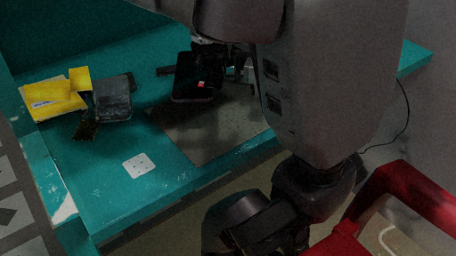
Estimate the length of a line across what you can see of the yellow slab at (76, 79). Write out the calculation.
Real size: about 4.3 cm
Edges: (70, 80), (89, 78)
Size in the image = sqrt((89 - 70)^2 + (80 - 78)^2) = 19 px
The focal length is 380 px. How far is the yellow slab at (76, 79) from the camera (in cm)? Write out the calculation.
Depth = focal length * real size / size in the image = 380 * 4.3 / 19 = 86.0 cm
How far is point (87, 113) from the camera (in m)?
0.82
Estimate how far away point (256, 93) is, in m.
0.88
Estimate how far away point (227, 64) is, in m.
0.81
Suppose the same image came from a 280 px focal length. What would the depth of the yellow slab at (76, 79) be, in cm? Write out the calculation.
Depth = focal length * real size / size in the image = 280 * 4.3 / 19 = 63.4 cm
